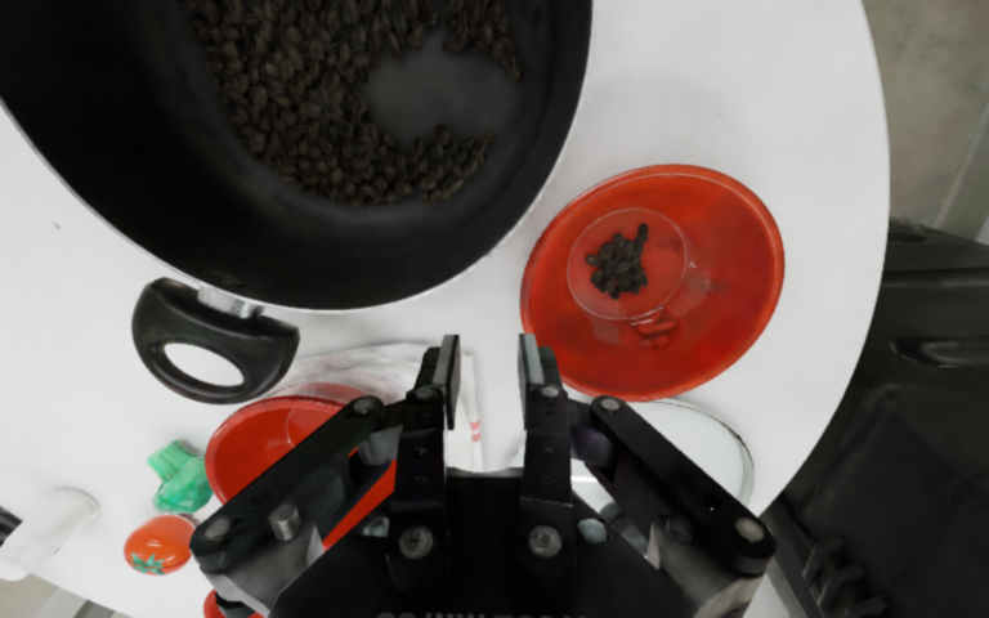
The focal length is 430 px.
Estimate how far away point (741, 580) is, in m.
0.10
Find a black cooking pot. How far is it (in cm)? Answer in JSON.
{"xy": [122, 120], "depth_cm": 22.8}
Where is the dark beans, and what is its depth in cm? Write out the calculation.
Position in the image: (392, 46)
Endpoints: (337, 68), (372, 13)
Apparent size = √((372 - 337)² + (68 - 13)²) = 65 px
Actual size ≈ 3.7 cm
Depth = focal length · actual size / apparent size = 430 · 3.7 / 65 = 24.5 cm
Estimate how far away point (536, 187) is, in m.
0.20
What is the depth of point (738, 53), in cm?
26.1
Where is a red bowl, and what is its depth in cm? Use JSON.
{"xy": [694, 281], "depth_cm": 31.7}
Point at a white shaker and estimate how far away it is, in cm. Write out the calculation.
Position in the image: (40, 528)
Endpoints: (28, 517), (59, 550)
Apparent size = √((59 - 28)² + (550 - 517)²) = 45 px
Actual size ≈ 4.1 cm
Depth = focal length · actual size / apparent size = 430 · 4.1 / 45 = 39.2 cm
